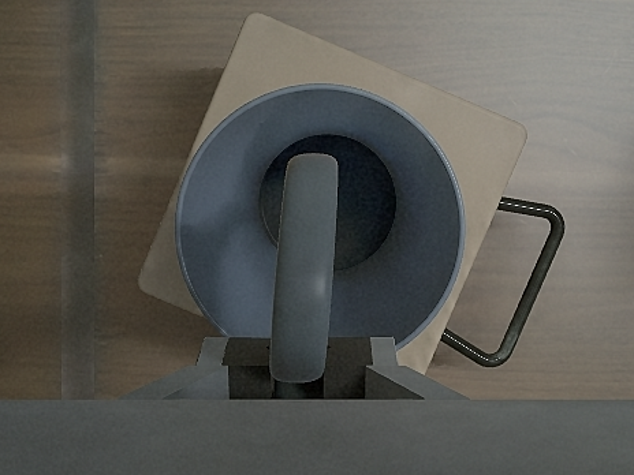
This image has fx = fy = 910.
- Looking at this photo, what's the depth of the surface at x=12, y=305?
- Roughly 0.571 m
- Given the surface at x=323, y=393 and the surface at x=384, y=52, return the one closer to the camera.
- The surface at x=323, y=393
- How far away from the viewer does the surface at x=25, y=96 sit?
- Roughly 0.560 m
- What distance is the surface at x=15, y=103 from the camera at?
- Roughly 0.560 m
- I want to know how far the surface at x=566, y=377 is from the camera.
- Roughly 0.566 m
